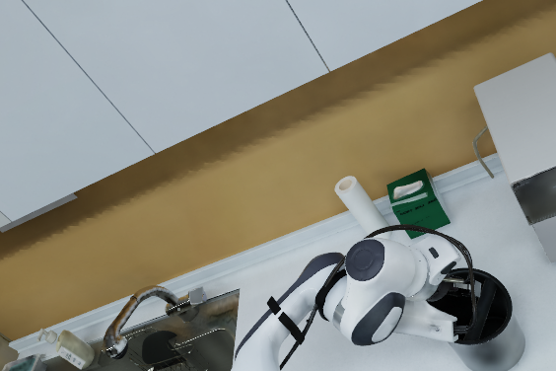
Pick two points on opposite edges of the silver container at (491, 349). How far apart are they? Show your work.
Physical size ≈ 13.9 cm
Opposite edges: (464, 363), (524, 334)
Apparent size = √((524 - 464)² + (363 - 334)²) = 67 px
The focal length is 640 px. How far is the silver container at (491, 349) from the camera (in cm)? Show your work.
Distance = focal length × physical size / apparent size = 640 × 13.9 / 67 = 132.8 cm
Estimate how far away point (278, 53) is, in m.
1.192
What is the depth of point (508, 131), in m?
1.267
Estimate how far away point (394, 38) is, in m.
1.165
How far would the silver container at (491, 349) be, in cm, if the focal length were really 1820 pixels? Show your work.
Distance = focal length × physical size / apparent size = 1820 × 13.9 / 67 = 377.6 cm
